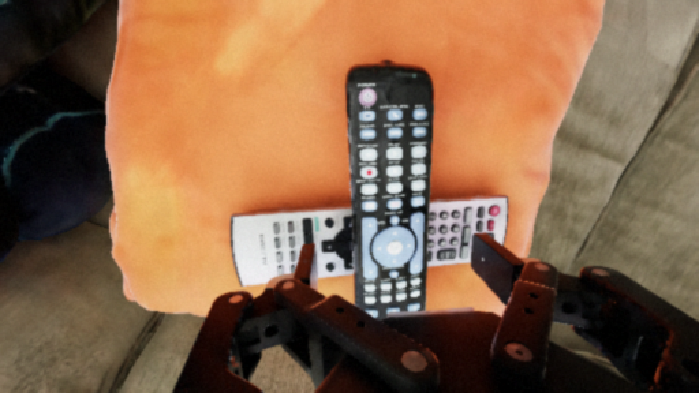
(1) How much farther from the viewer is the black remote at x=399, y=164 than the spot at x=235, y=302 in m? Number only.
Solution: 0.056
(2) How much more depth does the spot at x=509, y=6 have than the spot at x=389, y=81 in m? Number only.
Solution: 0.034
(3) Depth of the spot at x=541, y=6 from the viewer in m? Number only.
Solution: 0.187
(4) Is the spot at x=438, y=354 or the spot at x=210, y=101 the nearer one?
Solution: spot at x=438, y=354
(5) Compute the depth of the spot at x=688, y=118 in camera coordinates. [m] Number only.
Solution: 0.417
